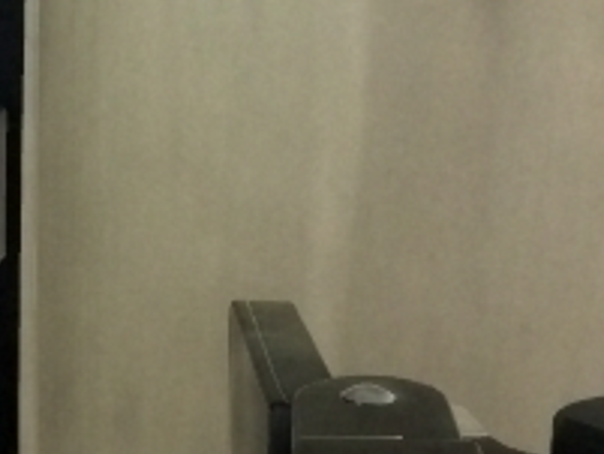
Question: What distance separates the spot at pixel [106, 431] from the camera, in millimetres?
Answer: about 236 millimetres

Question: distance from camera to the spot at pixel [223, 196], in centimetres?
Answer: about 23.0 centimetres

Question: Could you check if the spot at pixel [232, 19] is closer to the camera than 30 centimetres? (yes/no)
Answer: yes

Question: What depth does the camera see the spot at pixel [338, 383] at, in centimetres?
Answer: about 14.0 centimetres

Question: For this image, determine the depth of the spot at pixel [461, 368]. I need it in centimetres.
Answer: about 23.4 centimetres

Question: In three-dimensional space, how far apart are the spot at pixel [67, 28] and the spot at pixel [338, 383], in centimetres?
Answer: about 10.0 centimetres

